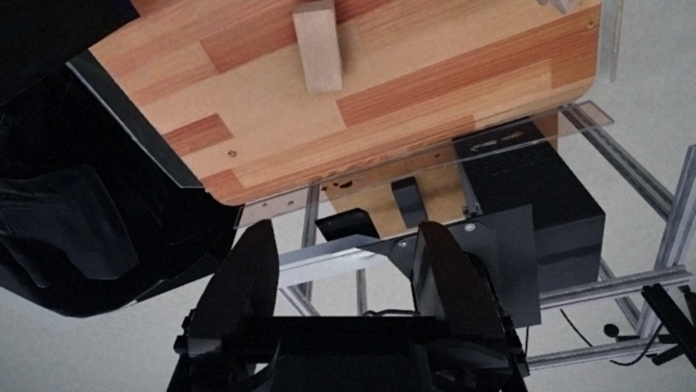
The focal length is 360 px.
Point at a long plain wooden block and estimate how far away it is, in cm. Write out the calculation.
Position in the image: (320, 69)
Edges: (299, 49), (337, 44)
Apparent span = sqrt((337 - 299)^2 + (49 - 44)^2) = 38 px
Actual span ≈ 3.0 cm
Depth = focal length * actual span / apparent span = 360 * 3.0 / 38 = 28.4 cm
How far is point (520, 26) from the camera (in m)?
0.287
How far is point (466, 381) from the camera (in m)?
0.095
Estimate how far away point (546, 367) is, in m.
0.646
